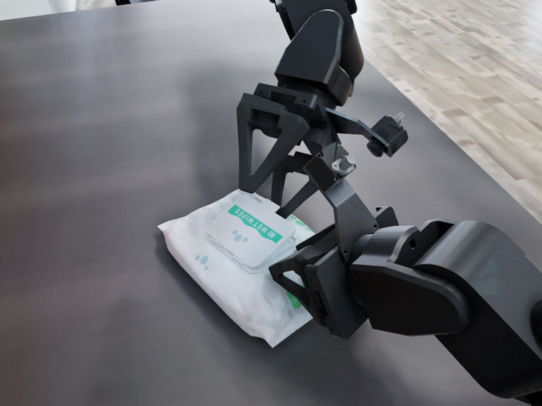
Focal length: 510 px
### Estimate how far from the lens the spot at column 146, row 206 is. (Unit: mm) Answer in JSON.
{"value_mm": 638}

### which one closer to camera, the spot at column 80, row 359 or the spot at column 41, row 255? Answer in JSON.
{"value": "spot at column 80, row 359"}

### Going by depth from the camera, is the spot at column 521, row 349 the nearer one relative to the spot at column 0, row 366? Answer in JSON.
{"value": true}

### Could you figure out which of the spot at column 527, row 312 and the spot at column 319, row 354 is farther away? Answer in JSON.
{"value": "spot at column 319, row 354"}

